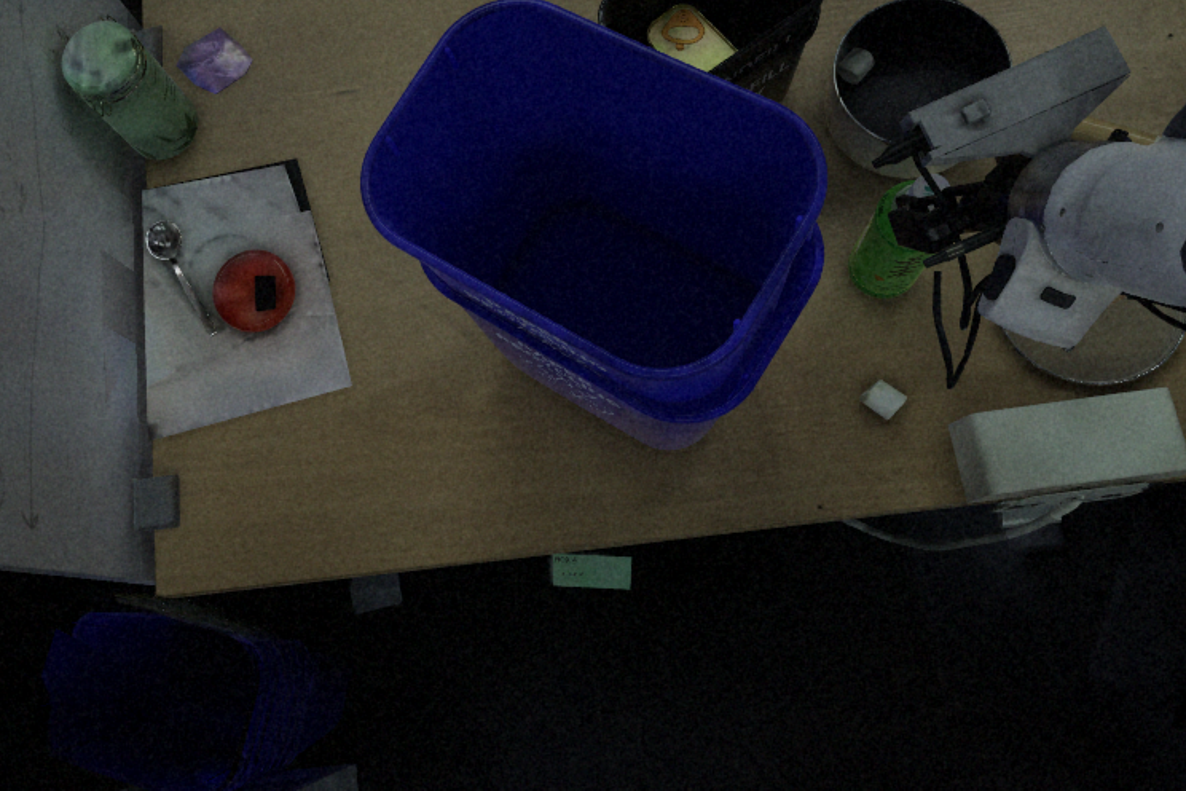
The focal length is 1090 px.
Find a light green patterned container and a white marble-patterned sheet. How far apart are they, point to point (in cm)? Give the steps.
Light green patterned container: at (134, 94), depth ≈ 115.0 cm
White marble-patterned sheet: at (306, 362), depth ≈ 117.9 cm
Offset across the image ≈ 33.3 cm
Depth offset = 117.9 - 115.0 = 2.9 cm
Distance = √(offset across the image² + depth offset²) = √(33.3² + 2.9²) = 33.4 cm
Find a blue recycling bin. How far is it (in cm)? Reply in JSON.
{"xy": [589, 181], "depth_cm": 98.9}
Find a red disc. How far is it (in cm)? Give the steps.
Pixel: (243, 284)
Opposite edges: (253, 248), (253, 331)
Size in the image = 331 - 248 = 83 px
True size ≈ 9.3 cm
Distance from the camera = focal length · true size / size in the image = 1090 · 9.3 / 83 = 122.1 cm
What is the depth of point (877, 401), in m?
1.041
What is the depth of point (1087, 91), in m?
0.690
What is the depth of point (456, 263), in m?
0.928
